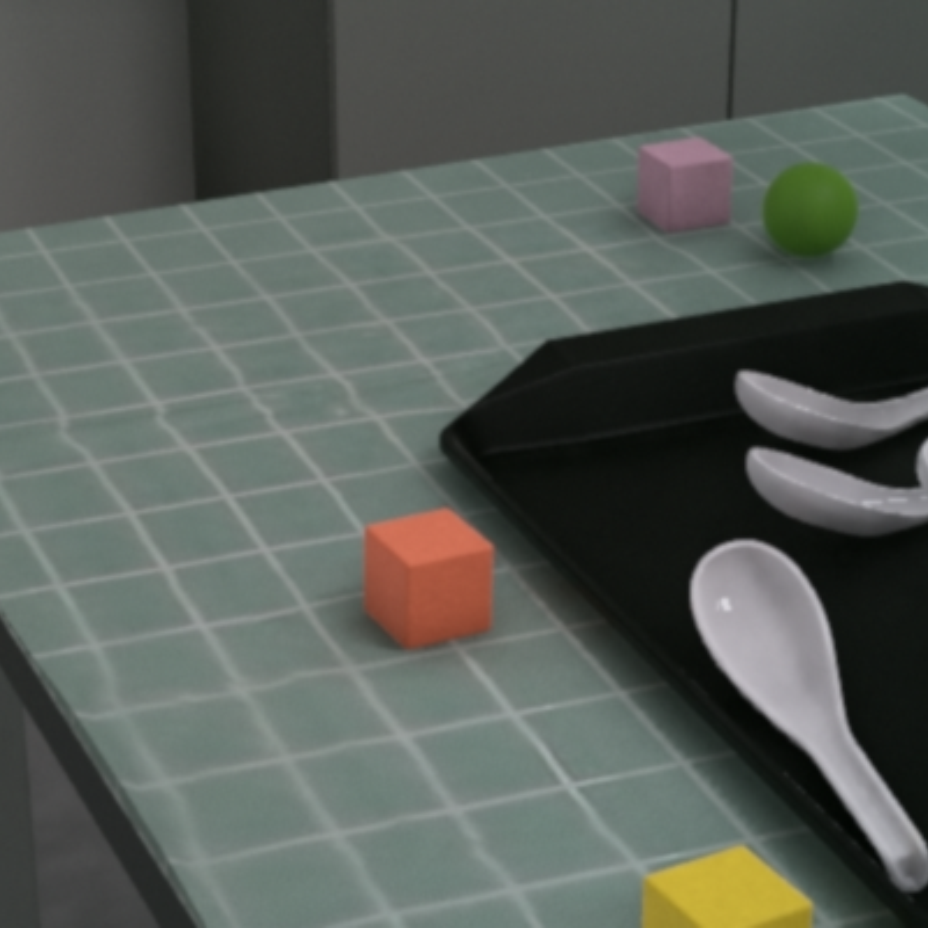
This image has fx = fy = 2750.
How far apart are the white spoon @ <882, 509> and the orange cube @ <416, 602> in real space, point to point? No need to be exact. Don't use digits.
Answer:
Nineteen centimetres.
Please work out how wide the pink cube @ <704, 175> is. No need to be exact. Don't use digits.
Answer:
Four centimetres.
is the green ball thinner than 2 centimetres across
Answer:
No.
Which is nearer to us in this shot, the pink cube @ <704, 175> or the white spoon @ <882, 509>?
Answer:
The white spoon.
